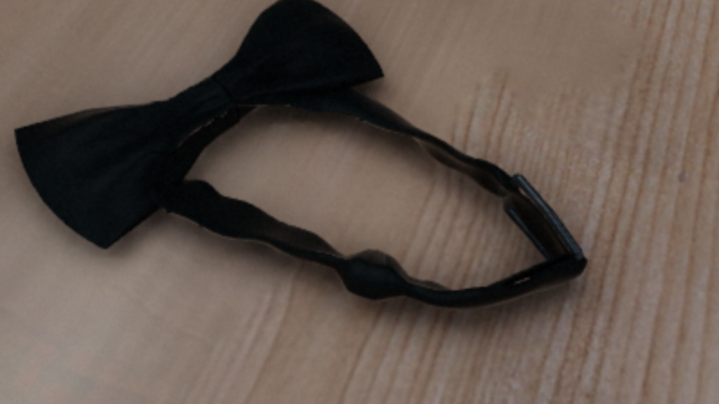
Quick sanity check: the spot at pixel <345, 101> more than 7 inches out from the camera?

Yes

Quick sanity check: the spot at pixel <323, 44> more than 6 inches out from the camera?

Yes

Quick sanity check: the spot at pixel <274, 244> more than 3 inches out from the camera?

Yes

Quick sanity check: the spot at pixel <109, 130> more than 20 inches out from the camera?

No

Quick sanity check: the spot at pixel <260, 238> more than 5 inches out from the camera?

Yes

Quick sanity check: the spot at pixel <453, 293> more than 5.4 inches out from the camera?

Yes

How far is the spot at pixel <372, 67> from me, looking through this camera? Use a full sentence.

From the lens, the spot at pixel <372, 67> is about 10 inches away.

Give the 3D distance separating the spot at pixel <274, 244> and the spot at pixel <345, 101>. Use a full sentence.

A straight line from the spot at pixel <274, 244> to the spot at pixel <345, 101> would be 2 inches long.

